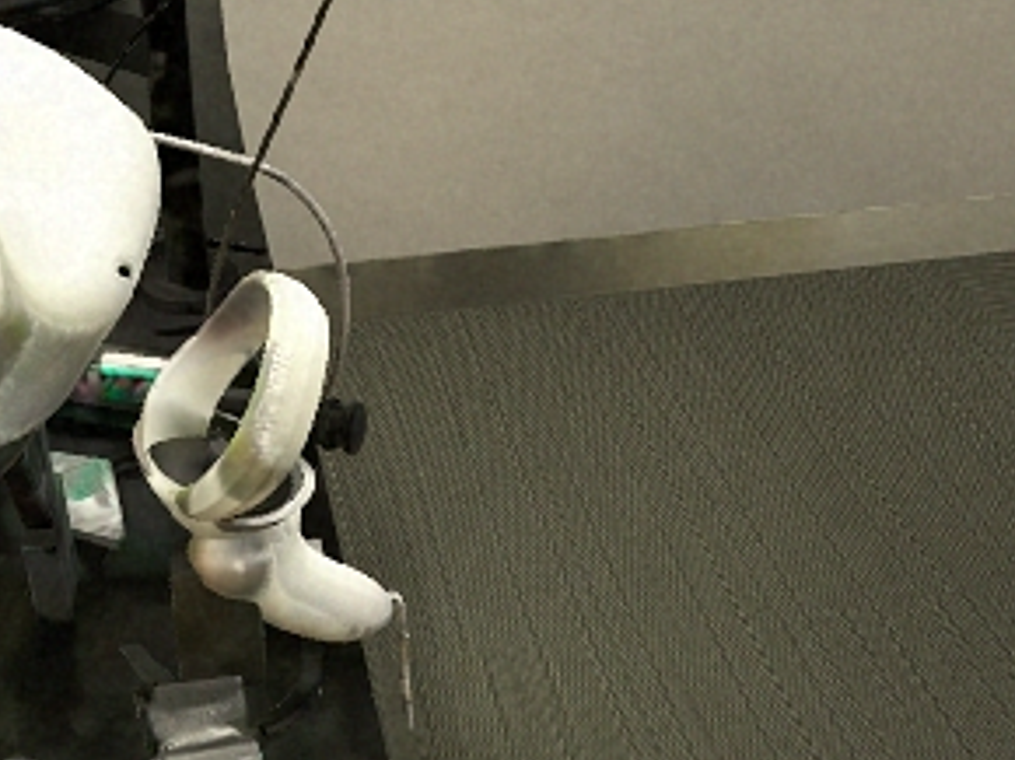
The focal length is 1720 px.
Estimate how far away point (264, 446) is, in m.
0.572
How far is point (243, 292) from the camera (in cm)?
62.8
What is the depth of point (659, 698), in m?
1.908
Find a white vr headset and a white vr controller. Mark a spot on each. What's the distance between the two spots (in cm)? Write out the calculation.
White vr headset: pixel (33, 299), depth ≈ 55.5 cm
White vr controller: pixel (239, 460), depth ≈ 57.3 cm
Offset in the image plane ≈ 8.5 cm
Depth offset = 57.3 - 55.5 = 1.8 cm
Distance = √(offset in the image plane² + depth offset²) = √(8.5² + 1.8²) = 8.7 cm
